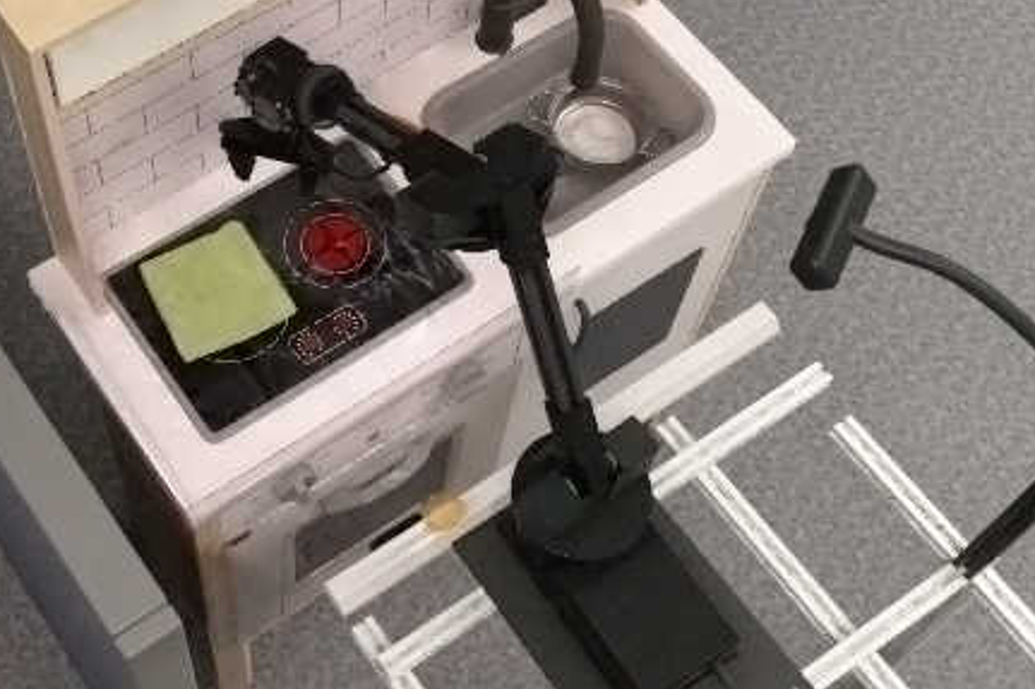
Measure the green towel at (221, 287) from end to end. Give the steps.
Actual size ≈ 10.7 cm
Opposite edges: (161, 317), (268, 264)
Apparent size = sqrt((268 - 161)^2 + (317 - 264)^2) = 119 px
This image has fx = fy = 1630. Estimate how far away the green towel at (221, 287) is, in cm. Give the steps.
Distance = focal length * actual size / apparent size = 1630 * 10.7 / 119 = 146.6 cm
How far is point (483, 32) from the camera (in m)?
1.53
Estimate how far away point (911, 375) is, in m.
2.09
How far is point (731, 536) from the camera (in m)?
2.00
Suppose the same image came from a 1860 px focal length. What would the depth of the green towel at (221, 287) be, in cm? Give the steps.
Distance = focal length * actual size / apparent size = 1860 * 10.7 / 119 = 167.2 cm
